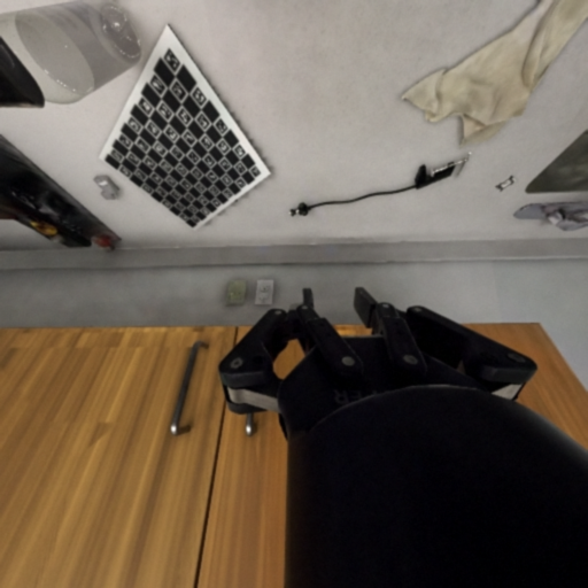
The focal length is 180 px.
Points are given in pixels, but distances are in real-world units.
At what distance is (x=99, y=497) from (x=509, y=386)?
0.380 metres

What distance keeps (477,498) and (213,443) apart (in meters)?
0.278

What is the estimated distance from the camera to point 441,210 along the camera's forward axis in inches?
26.43

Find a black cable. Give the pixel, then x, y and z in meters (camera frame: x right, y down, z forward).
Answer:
(424,180), at (0.395, -0.343, 0.556)

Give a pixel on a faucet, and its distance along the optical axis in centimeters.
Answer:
(540,213), 65.7 centimeters

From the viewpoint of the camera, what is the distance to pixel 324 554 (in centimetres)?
3.0

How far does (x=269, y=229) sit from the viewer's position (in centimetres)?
74.9

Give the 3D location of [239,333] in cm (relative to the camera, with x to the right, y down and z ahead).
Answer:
(-8.5, 6.2, 28.7)

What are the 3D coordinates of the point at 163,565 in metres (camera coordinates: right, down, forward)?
(-0.126, 0.263, 0.178)

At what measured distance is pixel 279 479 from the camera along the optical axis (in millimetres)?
204

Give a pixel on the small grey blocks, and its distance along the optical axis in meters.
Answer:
(108,190), 0.584 meters

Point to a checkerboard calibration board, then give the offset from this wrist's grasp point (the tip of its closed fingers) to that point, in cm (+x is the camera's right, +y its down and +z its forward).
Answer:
[194, 173], offset (-33.2, -36.0, 37.2)

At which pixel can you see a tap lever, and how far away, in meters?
(581,222), 0.587 meters

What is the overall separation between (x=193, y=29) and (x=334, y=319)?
0.744 meters

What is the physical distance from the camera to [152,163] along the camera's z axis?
0.528 meters

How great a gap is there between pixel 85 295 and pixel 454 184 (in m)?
1.423

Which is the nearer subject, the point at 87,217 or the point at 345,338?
the point at 345,338

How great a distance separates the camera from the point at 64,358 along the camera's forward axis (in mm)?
279

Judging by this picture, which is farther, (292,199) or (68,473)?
(292,199)

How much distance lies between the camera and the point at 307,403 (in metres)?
0.066

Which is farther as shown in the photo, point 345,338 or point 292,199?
point 292,199

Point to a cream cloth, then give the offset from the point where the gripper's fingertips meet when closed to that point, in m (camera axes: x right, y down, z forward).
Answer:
[494,94], offset (0.382, -0.417, 0.208)

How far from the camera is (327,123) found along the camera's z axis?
45.8 centimetres
